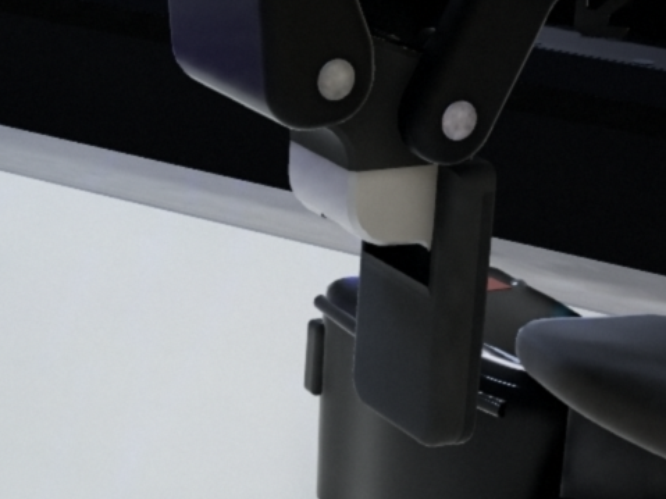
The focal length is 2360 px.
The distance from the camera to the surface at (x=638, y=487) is 0.31 m.
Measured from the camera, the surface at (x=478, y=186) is 0.29 m away.
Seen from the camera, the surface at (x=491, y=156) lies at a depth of 0.61 m.
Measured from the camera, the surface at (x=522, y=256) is 0.52 m away.
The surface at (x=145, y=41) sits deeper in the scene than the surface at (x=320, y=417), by 0.28 m.
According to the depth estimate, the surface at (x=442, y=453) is 0.34 m from the camera.
